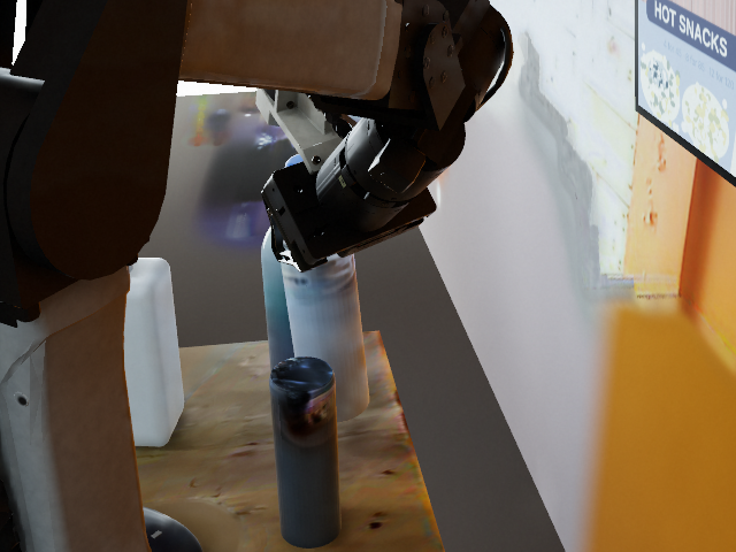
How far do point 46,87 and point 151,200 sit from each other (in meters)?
0.06

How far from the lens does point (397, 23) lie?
512 millimetres

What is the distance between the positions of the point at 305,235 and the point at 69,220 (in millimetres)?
341

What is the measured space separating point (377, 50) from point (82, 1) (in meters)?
0.20

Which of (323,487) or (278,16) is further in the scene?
(323,487)

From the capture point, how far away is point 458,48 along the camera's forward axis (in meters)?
0.60

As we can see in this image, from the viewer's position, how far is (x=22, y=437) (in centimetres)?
37.9

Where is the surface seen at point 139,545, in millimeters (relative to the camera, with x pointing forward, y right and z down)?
(442, -96, 113)

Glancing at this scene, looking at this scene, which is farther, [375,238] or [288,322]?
[288,322]

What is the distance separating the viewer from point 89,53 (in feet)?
1.06

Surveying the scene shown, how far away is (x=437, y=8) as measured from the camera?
54.6 cm

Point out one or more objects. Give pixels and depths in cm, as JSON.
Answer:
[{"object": "dark-topped cylinder", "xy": [301, 441], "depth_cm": 70.9}]

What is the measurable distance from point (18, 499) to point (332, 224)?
0.33 meters

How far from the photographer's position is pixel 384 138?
1.930ft

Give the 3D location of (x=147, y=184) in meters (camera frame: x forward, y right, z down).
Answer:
(0.360, -0.075, -0.031)

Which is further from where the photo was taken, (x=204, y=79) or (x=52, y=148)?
(x=204, y=79)

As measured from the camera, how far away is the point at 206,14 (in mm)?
391

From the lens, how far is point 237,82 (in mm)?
434
